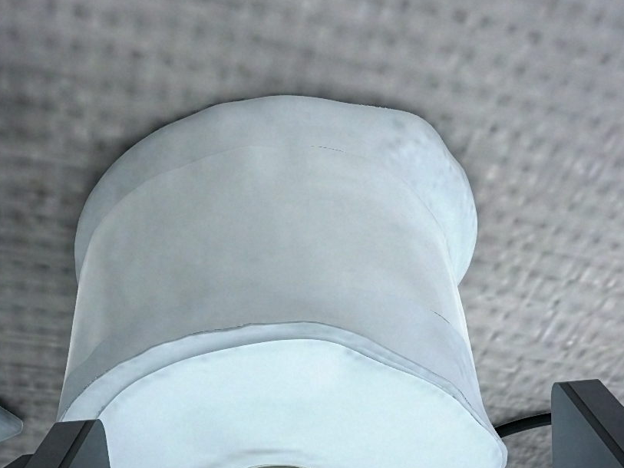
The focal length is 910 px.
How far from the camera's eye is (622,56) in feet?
0.878

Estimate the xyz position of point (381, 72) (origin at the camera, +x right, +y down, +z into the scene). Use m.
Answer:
(0.020, -0.048, 0.267)

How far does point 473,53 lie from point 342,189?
0.196 ft

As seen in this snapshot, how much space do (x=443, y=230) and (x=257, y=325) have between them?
3.92 inches

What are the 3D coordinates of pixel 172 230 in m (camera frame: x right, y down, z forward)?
(-0.036, -0.001, 0.237)

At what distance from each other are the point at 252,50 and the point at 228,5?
0.016 m

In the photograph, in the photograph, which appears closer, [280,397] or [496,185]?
[280,397]

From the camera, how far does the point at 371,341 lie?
20.1 cm

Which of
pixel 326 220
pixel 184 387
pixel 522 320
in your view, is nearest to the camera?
pixel 184 387

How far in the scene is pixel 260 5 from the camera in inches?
9.83

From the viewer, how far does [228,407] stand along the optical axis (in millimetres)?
212

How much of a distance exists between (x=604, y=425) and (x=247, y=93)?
0.558ft

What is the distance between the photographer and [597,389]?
0.139 metres

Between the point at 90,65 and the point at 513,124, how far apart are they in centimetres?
12.9

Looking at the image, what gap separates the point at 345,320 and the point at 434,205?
0.266 ft

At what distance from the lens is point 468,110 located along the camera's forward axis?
0.278 metres

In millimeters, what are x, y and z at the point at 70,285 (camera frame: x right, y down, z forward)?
(-86, 18, 323)

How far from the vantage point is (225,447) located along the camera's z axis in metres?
0.221

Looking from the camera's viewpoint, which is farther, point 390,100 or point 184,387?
point 390,100

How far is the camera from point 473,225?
296mm

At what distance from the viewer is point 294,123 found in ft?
0.854

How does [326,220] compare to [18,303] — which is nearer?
[326,220]

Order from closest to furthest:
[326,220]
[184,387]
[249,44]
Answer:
[184,387]
[326,220]
[249,44]
